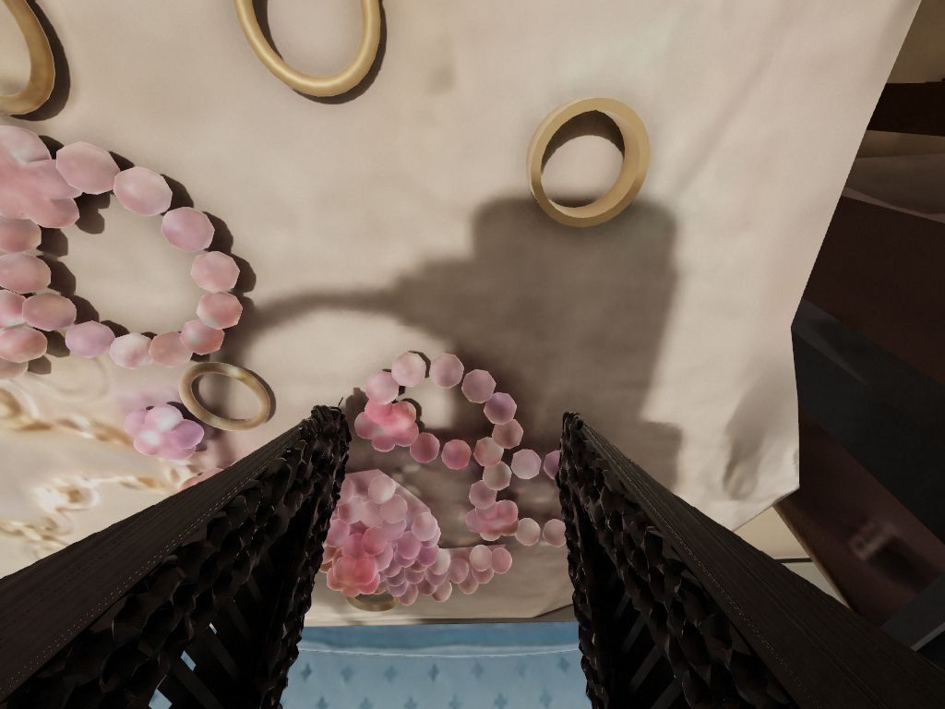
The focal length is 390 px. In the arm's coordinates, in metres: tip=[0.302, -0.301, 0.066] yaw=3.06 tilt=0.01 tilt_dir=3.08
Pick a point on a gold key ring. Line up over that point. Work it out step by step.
Gold key ring: pixel (43, 81)
Where the gripper would land: (454, 404)
Gap right in the picture: about -0.070 m
Gap up in the picture: about 0.072 m
Picture right, in the arm's axes = (cos(yaw), sin(yaw)) = (cos(3.06), sin(3.06)) = (-0.997, 0.082)
Picture up, in the arm's axes = (-sin(yaw), cos(yaw)) = (-0.082, -0.997)
Move = gap right * picture right + gap up * picture up = -0.070 * (-0.997, 0.082) + 0.072 * (-0.082, -0.997) = (0.064, -0.078) m
New position = tip + move = (0.302, -0.301) + (0.064, -0.078) = (0.366, -0.379) m
Length of the move = sqrt(0.064^2 + (-0.078)^2) = 0.101 m
Lined up already (within 0.02 m)? 0.101 >= 0.02, so no
